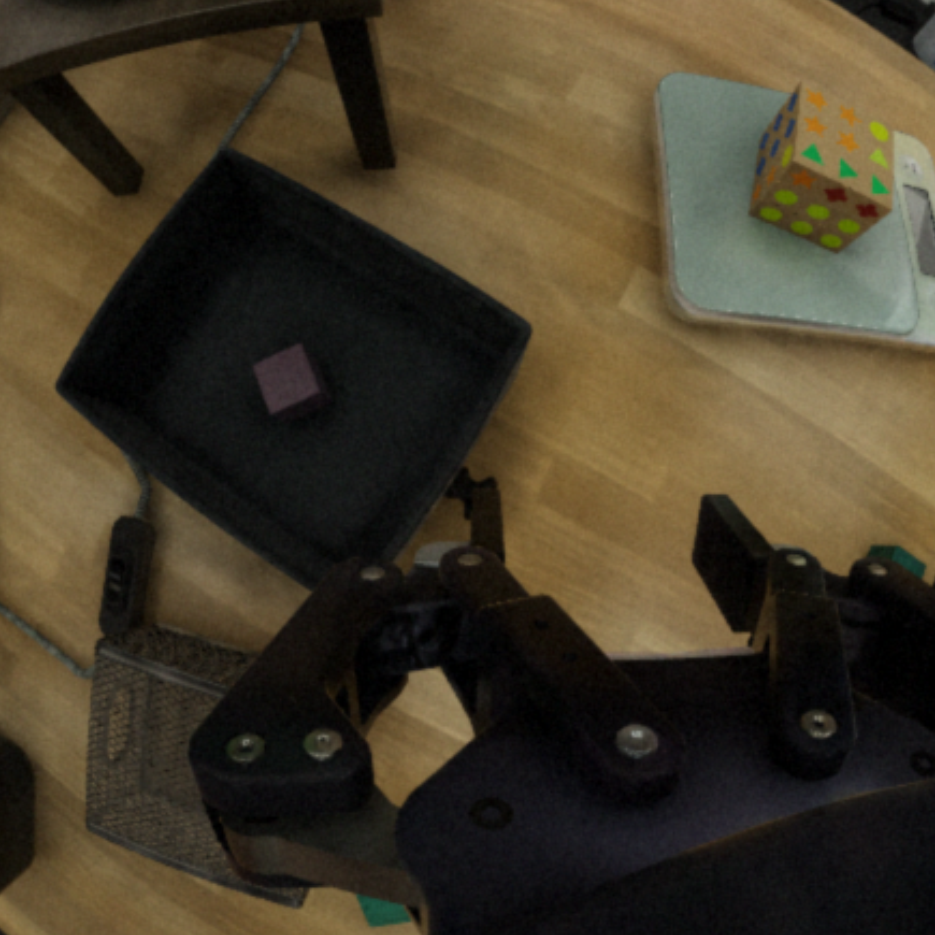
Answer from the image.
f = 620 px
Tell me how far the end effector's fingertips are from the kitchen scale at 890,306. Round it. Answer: ~24 centimeters.
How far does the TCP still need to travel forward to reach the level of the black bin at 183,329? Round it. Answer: ~14 centimeters.
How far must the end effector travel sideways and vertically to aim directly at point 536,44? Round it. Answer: Left 0 centimeters, up 20 centimeters.
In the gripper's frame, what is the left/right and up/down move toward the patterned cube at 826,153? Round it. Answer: Right 13 centimeters, up 12 centimeters.
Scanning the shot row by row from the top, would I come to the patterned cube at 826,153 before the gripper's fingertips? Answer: Yes.
